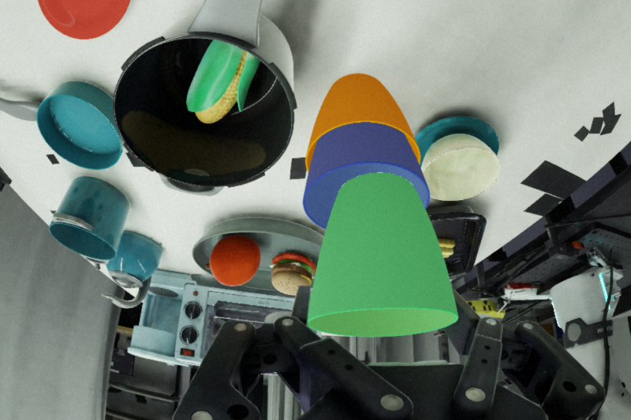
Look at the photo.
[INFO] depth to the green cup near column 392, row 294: 11.4 cm.
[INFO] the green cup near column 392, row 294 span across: 6.1 cm.
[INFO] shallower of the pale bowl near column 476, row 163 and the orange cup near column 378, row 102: The orange cup.
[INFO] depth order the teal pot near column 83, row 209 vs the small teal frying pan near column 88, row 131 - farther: The teal pot.
